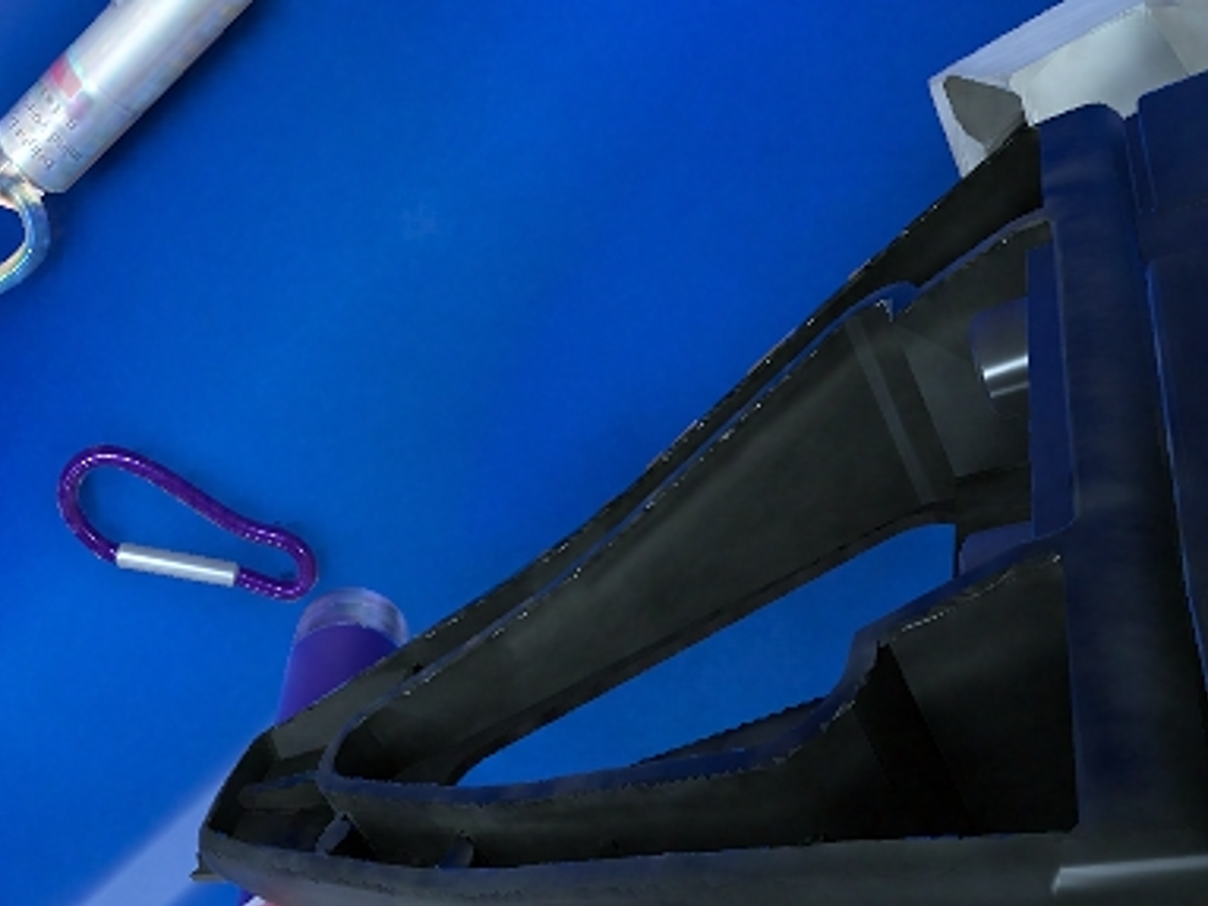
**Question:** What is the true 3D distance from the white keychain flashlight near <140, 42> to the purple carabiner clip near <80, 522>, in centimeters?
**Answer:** 8.3 cm.

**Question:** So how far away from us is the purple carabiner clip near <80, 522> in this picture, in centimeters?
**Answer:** 22.4 cm.

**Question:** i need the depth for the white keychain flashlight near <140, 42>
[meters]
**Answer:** 0.176 m.

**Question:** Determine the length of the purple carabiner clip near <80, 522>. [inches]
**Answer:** 1.8 in.

